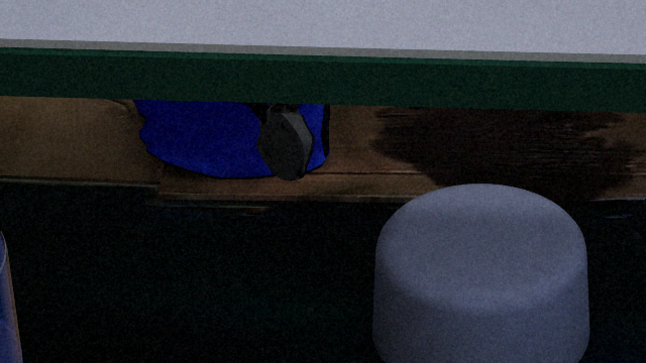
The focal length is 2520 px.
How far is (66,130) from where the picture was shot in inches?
81.92

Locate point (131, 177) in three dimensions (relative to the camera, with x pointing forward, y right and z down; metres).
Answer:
(2.019, -0.154, -0.003)

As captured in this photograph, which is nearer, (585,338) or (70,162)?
(585,338)

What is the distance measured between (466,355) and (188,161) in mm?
341

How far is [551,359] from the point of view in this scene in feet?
5.879

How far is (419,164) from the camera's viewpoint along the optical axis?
2014 millimetres

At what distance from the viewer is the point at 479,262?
178.2 centimetres

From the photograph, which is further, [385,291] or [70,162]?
[70,162]

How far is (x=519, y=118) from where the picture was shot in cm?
206.7

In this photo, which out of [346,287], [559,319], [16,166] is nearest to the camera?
[559,319]

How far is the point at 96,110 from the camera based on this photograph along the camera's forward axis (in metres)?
2.106

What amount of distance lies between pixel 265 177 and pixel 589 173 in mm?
257

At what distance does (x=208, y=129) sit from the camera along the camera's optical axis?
2039mm

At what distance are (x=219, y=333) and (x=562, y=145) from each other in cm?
34.7

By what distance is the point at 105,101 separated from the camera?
2.119m

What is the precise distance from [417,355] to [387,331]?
0.033 meters

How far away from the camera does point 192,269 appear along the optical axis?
193.0cm

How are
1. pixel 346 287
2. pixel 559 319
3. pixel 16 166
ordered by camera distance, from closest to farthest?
pixel 559 319, pixel 346 287, pixel 16 166

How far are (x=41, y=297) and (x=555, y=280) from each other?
0.402 meters

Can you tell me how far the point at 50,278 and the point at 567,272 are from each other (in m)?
0.410

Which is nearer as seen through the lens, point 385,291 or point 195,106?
point 385,291

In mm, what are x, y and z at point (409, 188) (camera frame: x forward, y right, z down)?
(1987, 68, 5)

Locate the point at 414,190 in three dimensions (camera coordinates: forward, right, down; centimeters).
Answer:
(198.5, 7.2, 0.7)
